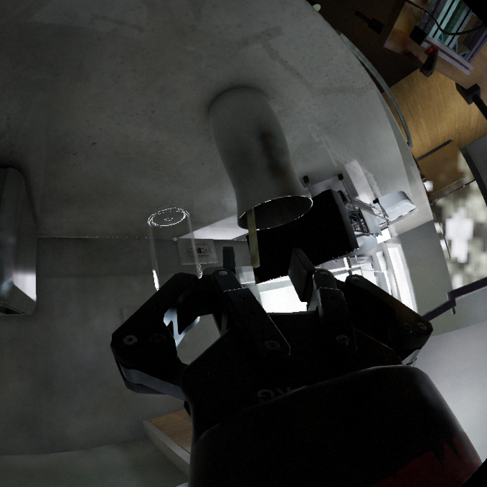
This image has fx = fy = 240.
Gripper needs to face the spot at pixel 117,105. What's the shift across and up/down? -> 15.1cm to the left / 14.0cm up
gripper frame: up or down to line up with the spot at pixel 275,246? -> down
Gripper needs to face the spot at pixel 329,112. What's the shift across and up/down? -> 14.5cm to the right / 15.1cm up
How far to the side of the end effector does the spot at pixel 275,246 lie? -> 10.6cm to the right
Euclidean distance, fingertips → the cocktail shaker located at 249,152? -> 11.5cm
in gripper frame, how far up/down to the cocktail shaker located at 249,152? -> 7.5cm up
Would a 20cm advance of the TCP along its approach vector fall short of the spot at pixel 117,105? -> no
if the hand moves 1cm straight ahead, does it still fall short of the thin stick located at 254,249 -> yes
